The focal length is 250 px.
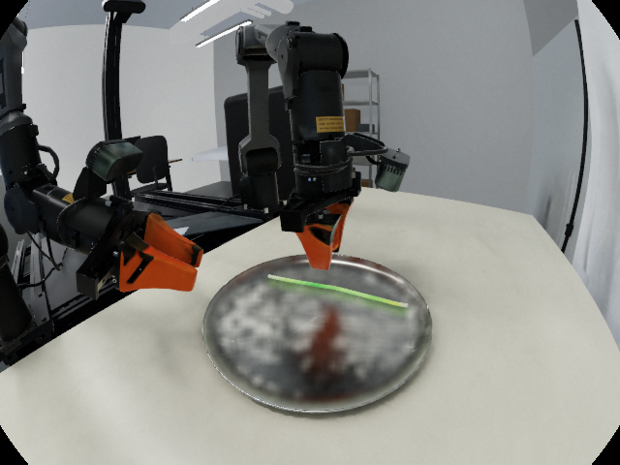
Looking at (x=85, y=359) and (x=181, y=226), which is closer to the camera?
(x=85, y=359)

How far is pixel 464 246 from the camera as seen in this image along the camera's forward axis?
43.2cm

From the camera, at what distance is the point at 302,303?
30.7 centimetres

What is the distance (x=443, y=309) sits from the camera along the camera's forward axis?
10.93 inches

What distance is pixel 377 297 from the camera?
30.1 centimetres

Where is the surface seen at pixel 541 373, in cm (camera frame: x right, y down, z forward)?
(24.2, 14.8, 15.3)

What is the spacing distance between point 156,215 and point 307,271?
228 millimetres

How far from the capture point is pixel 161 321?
26.8 centimetres

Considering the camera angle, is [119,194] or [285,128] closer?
[119,194]

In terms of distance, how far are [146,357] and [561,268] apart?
2.245 feet

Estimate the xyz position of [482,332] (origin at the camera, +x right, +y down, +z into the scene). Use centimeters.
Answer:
(20.2, 11.7, 22.9)

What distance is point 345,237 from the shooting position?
491 millimetres

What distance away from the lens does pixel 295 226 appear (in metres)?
0.214

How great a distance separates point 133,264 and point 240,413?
155mm

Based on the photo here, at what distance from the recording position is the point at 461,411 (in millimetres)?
149

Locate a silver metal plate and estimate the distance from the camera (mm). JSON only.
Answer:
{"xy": [364, 350], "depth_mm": 231}

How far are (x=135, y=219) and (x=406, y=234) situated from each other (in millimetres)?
471
